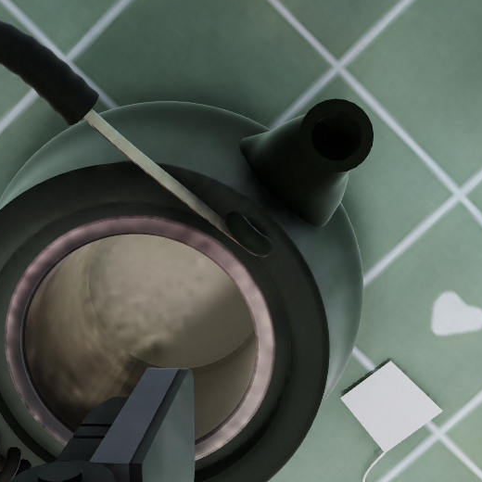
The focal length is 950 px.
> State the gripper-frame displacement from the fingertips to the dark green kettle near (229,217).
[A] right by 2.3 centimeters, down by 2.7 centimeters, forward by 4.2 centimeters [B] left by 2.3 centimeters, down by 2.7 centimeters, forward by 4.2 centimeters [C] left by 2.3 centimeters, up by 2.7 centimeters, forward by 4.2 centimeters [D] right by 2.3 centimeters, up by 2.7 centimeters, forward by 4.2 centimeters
C
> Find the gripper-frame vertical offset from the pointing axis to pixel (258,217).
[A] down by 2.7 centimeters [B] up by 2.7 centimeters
B
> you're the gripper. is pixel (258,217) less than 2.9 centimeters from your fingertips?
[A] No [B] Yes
A
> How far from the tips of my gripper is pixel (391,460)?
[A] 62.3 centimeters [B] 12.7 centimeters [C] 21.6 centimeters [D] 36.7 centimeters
B
